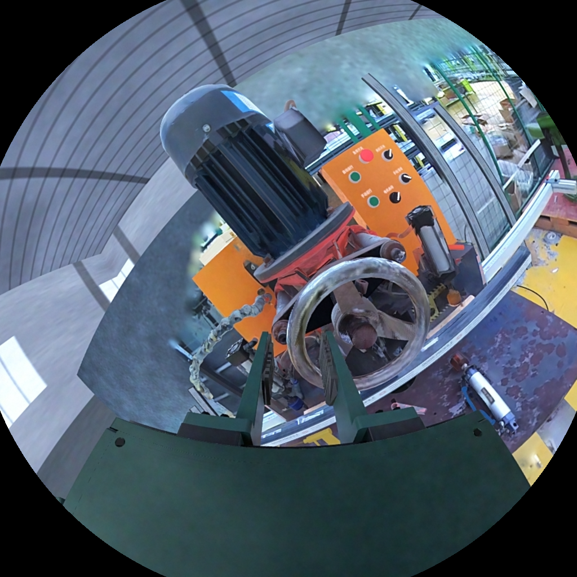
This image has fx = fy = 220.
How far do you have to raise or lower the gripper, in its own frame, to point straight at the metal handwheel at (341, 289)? up by 40 millimetres
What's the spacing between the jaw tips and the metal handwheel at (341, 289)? about 50 millimetres
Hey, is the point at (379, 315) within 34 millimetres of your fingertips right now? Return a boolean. false
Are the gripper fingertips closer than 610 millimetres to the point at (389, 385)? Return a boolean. true
